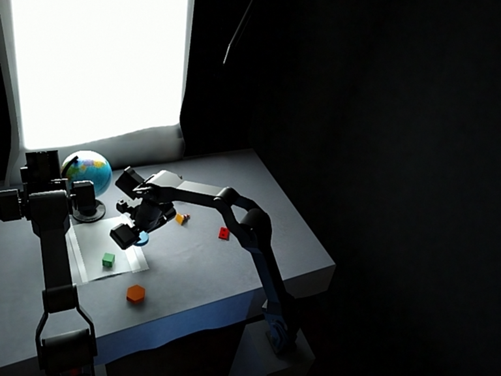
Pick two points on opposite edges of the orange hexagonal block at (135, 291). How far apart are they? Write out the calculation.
Physical size ≈ 5.1 cm
Edges: (135, 284), (135, 303)
Size in pixels = 303 - 284 = 19 px
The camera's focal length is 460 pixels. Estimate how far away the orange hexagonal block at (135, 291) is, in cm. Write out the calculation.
Distance from the camera = focal length · physical size / size in pixels = 460 · 5.1 / 19 = 123.5 cm
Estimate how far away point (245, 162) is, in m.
1.701
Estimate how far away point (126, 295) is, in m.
1.179
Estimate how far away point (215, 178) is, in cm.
160.2
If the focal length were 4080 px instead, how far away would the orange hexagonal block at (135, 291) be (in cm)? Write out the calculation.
Distance from the camera = focal length · physical size / size in pixels = 4080 · 5.1 / 19 = 1095.2 cm
